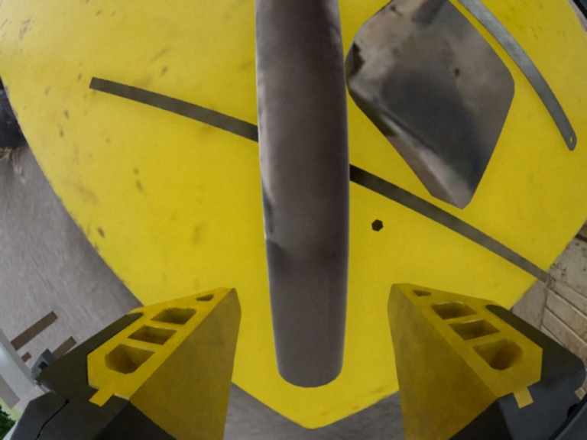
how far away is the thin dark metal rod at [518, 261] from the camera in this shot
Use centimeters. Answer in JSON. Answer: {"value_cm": 11.0}
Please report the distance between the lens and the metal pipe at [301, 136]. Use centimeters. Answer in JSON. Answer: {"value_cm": 7.2}
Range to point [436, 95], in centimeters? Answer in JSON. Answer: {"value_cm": 7.6}
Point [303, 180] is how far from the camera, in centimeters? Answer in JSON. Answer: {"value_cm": 7.5}
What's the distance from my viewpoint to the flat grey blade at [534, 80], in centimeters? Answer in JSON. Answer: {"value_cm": 8.5}
